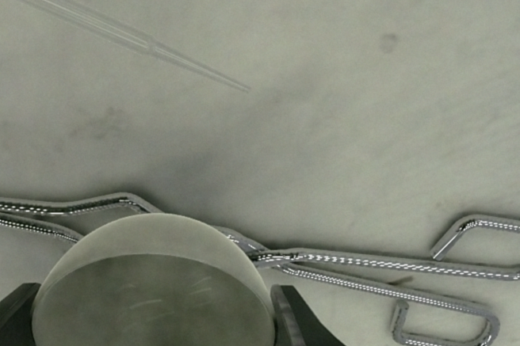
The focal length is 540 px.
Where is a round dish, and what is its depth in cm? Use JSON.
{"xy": [181, 302], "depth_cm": 17.1}
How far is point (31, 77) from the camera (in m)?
0.182
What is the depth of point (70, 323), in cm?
15.7
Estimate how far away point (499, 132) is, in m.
0.196
